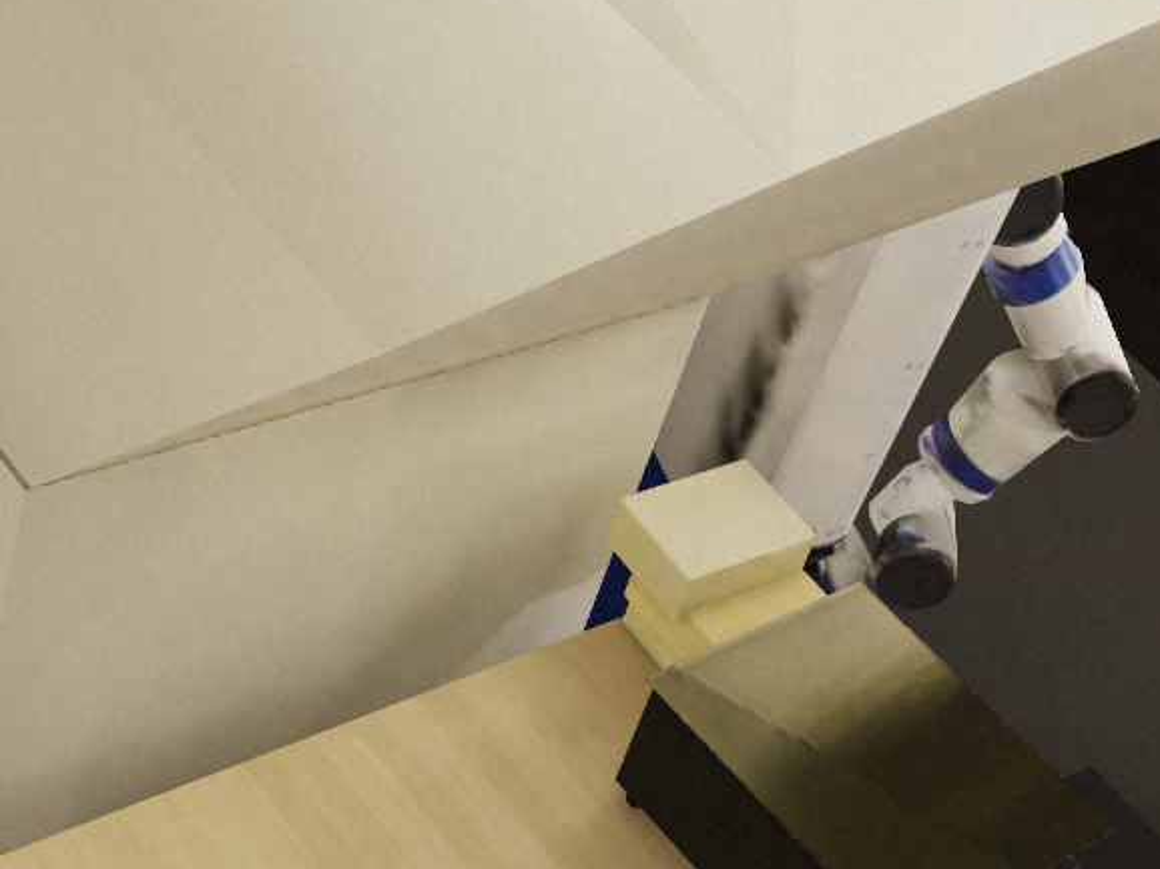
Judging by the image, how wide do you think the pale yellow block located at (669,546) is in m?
~0.17 metres.
